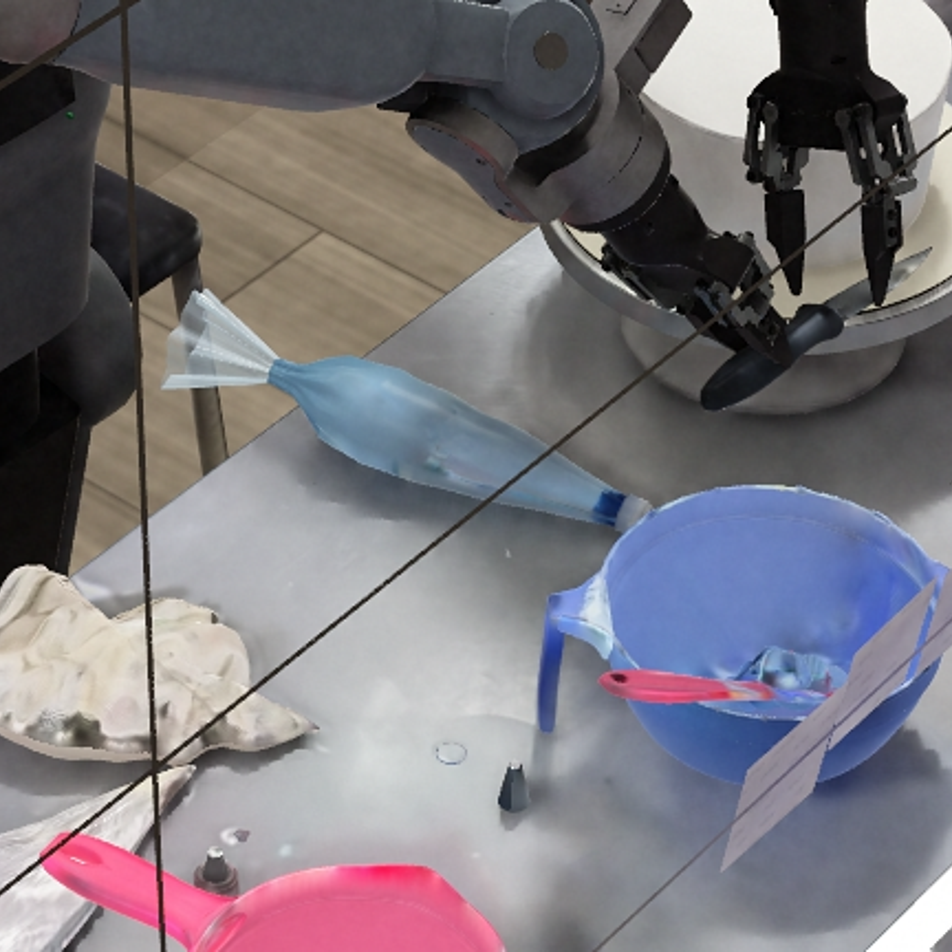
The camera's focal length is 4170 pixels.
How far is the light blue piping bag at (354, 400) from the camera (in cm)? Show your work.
Actual span ≈ 5.8 cm
Endpoints: (335, 448), (370, 361)
Span in the image = √((370 − 335)² + (448 − 361)²) = 94 px
Distance from the camera = focal length × actual span / span in the image = 4170 × 5.8 / 94 = 257.3 cm
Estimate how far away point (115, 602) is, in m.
2.470
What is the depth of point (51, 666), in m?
2.375
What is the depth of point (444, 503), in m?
2.543
